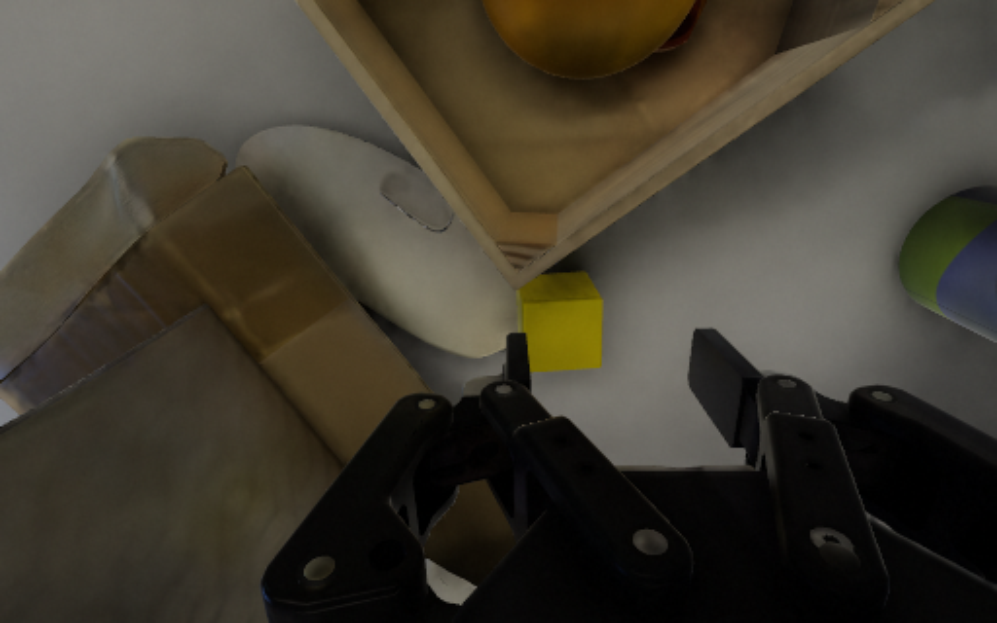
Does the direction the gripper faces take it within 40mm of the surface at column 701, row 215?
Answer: nope
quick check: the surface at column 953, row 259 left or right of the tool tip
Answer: right
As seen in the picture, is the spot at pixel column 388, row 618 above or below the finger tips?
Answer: below
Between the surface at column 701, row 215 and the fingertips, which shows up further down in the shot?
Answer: the fingertips
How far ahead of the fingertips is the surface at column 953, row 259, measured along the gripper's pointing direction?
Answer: 12mm
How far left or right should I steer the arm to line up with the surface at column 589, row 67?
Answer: left by 8mm
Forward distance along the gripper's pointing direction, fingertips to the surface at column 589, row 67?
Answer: 24mm
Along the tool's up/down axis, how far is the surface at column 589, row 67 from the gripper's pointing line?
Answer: up by 90mm
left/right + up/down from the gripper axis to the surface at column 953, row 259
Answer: right by 119mm; up by 29mm
